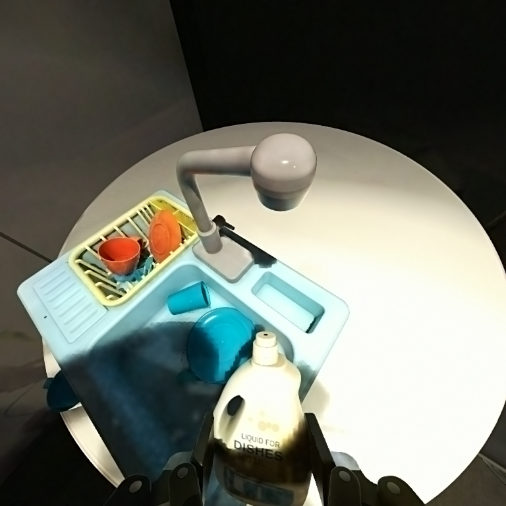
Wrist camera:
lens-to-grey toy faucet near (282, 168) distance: 4 in
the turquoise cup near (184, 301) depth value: 11 in
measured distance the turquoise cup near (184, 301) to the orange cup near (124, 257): 6 in
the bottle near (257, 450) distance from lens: 4 in
